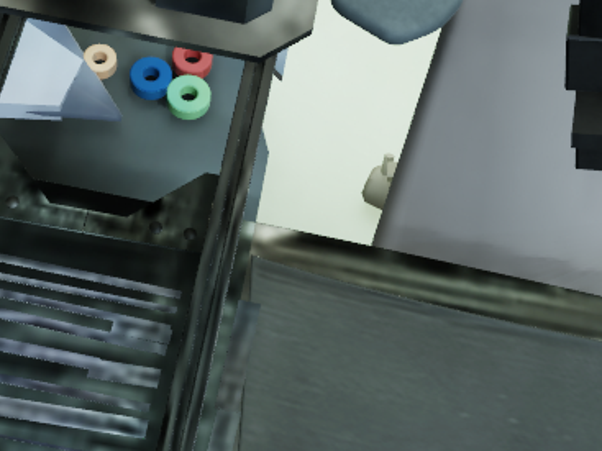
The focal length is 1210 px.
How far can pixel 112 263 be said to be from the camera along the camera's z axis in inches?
29.86

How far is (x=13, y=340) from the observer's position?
73.1 cm

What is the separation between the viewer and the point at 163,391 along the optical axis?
0.729 metres

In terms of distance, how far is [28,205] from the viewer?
0.765 m

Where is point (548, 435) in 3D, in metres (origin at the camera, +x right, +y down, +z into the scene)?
(0.152, 0.129, 0.741)

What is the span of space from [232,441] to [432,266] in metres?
0.170

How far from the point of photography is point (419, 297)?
77.1 centimetres

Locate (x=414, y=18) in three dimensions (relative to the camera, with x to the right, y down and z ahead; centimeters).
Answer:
(10.1, -18.4, 106.4)

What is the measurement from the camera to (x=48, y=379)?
0.725 m

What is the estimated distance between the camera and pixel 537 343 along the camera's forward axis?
0.765 m

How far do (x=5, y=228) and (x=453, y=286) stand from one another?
28.2 cm

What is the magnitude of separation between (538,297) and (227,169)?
0.218m

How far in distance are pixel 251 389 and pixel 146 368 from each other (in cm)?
6.3

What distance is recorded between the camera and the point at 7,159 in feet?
2.546

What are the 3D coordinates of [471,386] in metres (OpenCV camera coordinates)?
(0.106, 0.099, 0.749)

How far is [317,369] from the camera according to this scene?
29.25 inches
